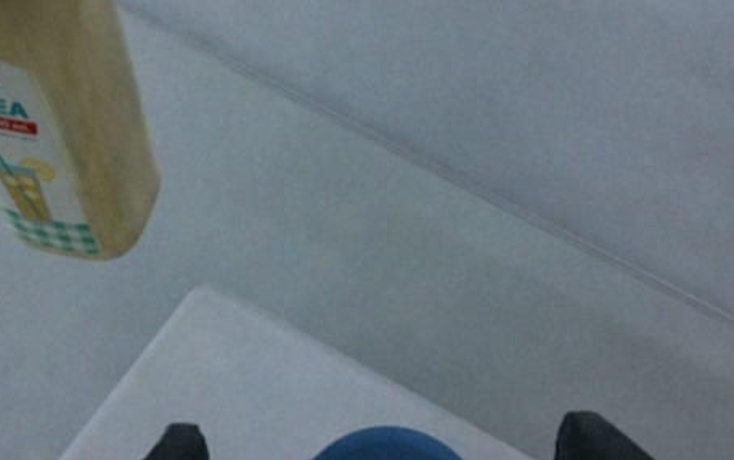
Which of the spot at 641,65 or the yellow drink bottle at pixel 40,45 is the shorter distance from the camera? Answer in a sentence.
Pretty sure it's the yellow drink bottle at pixel 40,45.
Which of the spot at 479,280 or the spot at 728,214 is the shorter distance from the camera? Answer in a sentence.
Pretty sure it's the spot at 728,214.
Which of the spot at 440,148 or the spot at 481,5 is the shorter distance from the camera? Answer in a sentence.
Pretty sure it's the spot at 481,5.
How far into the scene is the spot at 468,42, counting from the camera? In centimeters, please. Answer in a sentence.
That's 42.2 cm.
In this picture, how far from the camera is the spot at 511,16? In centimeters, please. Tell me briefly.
39.3 cm, roughly.
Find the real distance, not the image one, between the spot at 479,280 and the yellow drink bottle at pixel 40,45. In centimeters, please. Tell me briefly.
Roughly 29.8 cm in a straight line.
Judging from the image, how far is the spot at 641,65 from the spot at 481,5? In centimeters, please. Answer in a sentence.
It comes to 8.2 cm.
